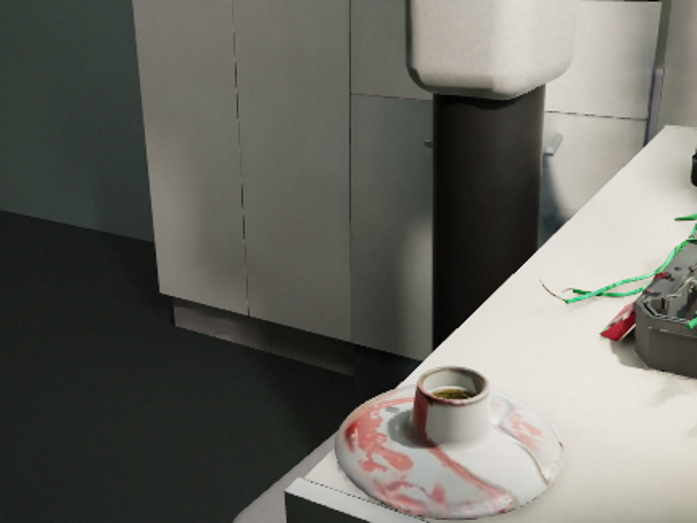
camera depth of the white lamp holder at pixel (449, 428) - 0.49 metres
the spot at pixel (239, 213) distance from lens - 2.04 metres
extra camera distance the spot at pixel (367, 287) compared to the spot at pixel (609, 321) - 1.24 metres
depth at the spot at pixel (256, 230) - 2.03 metres
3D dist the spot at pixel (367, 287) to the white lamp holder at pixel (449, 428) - 1.42 metres
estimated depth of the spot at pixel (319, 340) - 2.10 metres
